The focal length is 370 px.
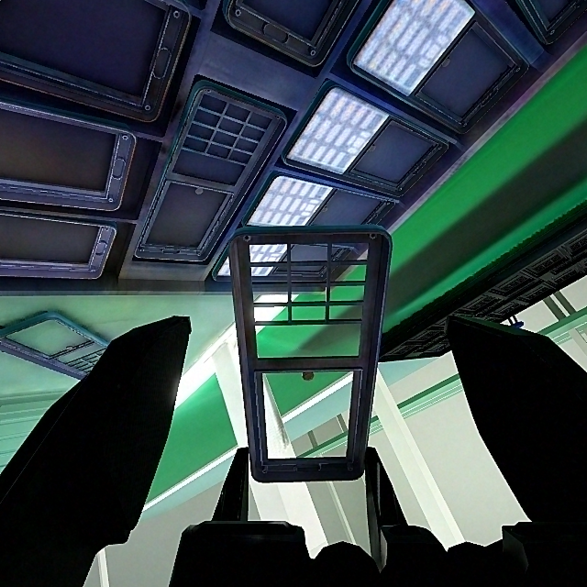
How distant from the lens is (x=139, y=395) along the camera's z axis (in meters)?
0.072

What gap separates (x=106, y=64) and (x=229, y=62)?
53mm

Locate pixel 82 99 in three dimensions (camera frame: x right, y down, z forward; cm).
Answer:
(-9.3, -8.5, 16.1)

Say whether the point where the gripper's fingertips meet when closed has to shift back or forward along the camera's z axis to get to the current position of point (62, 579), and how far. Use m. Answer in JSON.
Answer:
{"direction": "back", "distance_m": 0.052}

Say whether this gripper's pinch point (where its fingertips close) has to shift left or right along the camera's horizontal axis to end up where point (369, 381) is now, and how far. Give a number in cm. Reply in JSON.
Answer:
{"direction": "right", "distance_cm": 2.4}

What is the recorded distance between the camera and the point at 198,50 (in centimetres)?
16.1

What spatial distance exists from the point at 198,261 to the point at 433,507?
742 mm

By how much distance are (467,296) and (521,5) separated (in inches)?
19.21

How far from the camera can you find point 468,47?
0.221 meters

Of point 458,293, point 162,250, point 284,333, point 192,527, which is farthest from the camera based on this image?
point 458,293

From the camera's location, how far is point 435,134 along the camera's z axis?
10.58 inches

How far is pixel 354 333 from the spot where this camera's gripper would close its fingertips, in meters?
0.558

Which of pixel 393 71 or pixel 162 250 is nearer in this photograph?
pixel 393 71

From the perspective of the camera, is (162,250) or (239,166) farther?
(162,250)

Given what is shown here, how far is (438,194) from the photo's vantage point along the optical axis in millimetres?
366

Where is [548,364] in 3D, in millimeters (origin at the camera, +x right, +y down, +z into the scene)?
(48, 13, 70)

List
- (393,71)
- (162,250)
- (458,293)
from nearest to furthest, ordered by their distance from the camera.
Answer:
(393,71), (162,250), (458,293)

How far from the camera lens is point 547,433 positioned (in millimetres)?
67

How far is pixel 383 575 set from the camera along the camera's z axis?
25 mm

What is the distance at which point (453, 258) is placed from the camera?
52.5 centimetres

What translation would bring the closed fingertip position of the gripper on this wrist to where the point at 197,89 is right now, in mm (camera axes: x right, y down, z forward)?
(-54, -106, 66)

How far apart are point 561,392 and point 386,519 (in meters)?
0.111

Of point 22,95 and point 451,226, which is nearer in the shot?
point 22,95

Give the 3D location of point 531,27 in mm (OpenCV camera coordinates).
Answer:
(146, -163, 226)

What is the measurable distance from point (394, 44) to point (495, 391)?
0.634 feet

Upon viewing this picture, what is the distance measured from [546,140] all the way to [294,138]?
0.929ft

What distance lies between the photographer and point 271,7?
0.539 ft
